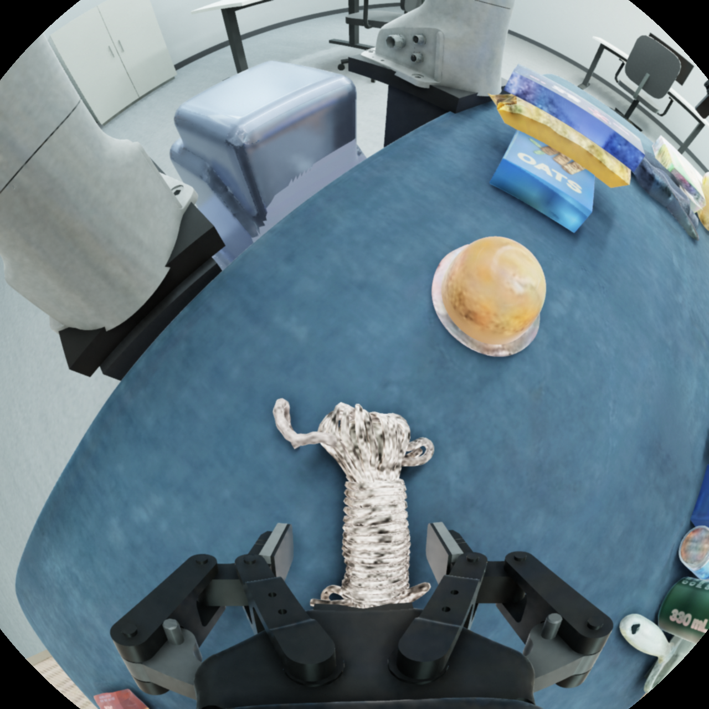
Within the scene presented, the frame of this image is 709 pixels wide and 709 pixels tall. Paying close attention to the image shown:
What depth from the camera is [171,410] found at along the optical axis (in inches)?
7.60

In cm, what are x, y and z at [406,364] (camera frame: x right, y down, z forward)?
(3.5, 0.6, 20.2)

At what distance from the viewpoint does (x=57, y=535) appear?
15.5cm

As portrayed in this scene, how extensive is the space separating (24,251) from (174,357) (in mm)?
138

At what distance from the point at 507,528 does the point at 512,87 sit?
396 mm

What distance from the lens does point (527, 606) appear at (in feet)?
0.22

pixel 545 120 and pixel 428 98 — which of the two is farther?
pixel 428 98

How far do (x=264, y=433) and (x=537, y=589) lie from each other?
0.561 feet

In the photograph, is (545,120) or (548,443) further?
(545,120)

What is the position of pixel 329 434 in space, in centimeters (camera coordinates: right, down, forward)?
(-1.3, 4.1, 15.5)

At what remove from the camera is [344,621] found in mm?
66

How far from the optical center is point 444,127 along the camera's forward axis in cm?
28.6

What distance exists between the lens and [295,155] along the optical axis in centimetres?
32.8

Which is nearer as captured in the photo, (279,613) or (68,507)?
(279,613)

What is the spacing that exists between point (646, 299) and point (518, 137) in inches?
8.60

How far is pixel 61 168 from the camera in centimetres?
9.2

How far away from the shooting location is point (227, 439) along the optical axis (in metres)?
0.19

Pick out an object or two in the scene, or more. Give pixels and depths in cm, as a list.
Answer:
- orange-brown dome [476, 287]: 17.6 cm
- blue snack box [562, 185]: 21.3 cm
- grey cloth [657, 183]: 25.1 cm
- coiled rope [359, 438]: 14.9 cm
